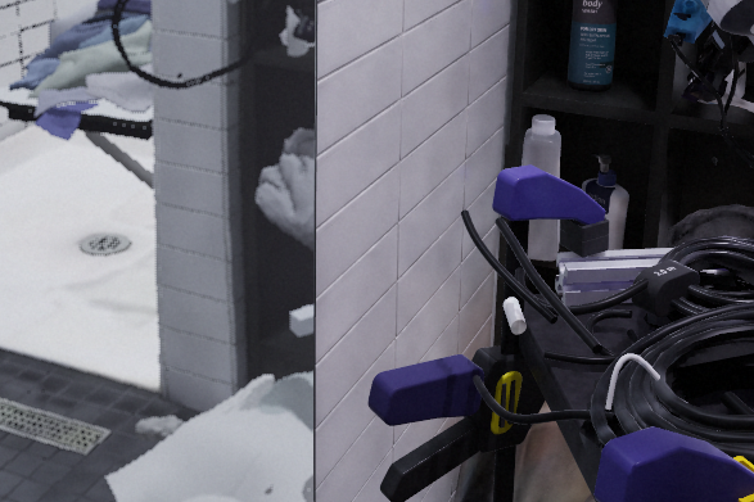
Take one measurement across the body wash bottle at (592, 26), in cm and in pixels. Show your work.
Physical size ≈ 6.2 cm
Endpoints: (571, 25), (616, 28)
Apparent size = √((616 − 571)² + (28 − 25)²) = 45 px
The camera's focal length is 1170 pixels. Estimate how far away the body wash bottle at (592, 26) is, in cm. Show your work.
Distance = focal length × physical size / apparent size = 1170 × 6.2 / 45 = 161.2 cm
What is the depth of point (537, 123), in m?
1.625
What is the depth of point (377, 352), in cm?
132.6
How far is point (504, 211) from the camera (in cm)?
69.8
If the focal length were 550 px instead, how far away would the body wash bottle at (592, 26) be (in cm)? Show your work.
Distance = focal length × physical size / apparent size = 550 × 6.2 / 45 = 75.8 cm
